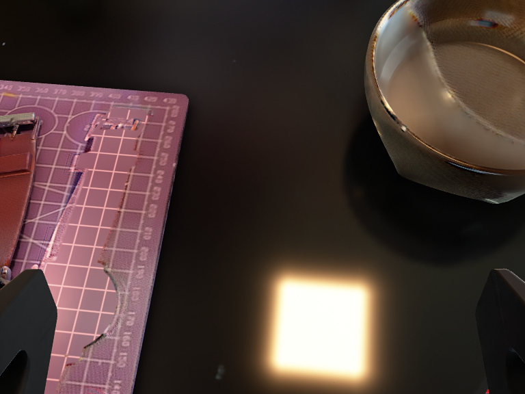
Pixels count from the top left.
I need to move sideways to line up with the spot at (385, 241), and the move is 5.6 centimeters to the right.
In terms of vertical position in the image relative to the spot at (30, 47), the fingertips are further down.
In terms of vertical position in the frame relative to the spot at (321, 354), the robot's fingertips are further up.
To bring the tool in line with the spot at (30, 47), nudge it left.
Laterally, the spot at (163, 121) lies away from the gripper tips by 5.2 centimeters to the left.
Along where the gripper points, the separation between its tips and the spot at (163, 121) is 17.2 centimeters.
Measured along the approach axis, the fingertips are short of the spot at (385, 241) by 11.2 centimeters.
